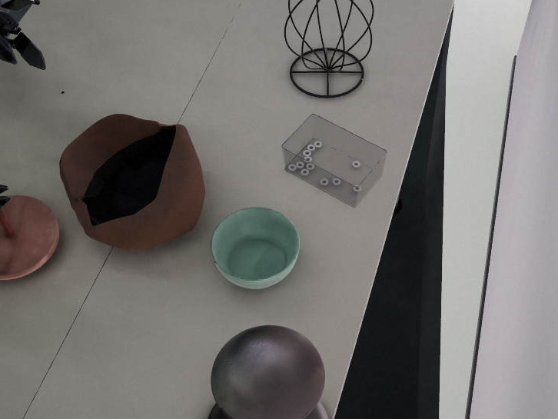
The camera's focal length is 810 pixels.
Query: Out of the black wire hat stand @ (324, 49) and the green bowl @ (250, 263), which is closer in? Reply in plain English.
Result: Should be the green bowl.
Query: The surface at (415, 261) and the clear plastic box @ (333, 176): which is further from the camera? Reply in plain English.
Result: My answer is the surface at (415, 261).
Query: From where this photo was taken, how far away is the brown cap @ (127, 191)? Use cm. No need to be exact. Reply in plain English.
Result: It's roughly 132 cm from the lens.
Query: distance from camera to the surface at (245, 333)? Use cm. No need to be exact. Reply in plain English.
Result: Maybe 93 cm.
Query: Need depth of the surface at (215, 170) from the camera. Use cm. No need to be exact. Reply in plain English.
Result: Roughly 135 cm.
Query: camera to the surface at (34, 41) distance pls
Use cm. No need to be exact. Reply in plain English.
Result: Roughly 155 cm.
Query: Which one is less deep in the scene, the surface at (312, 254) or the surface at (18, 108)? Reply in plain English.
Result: Should be the surface at (312, 254).
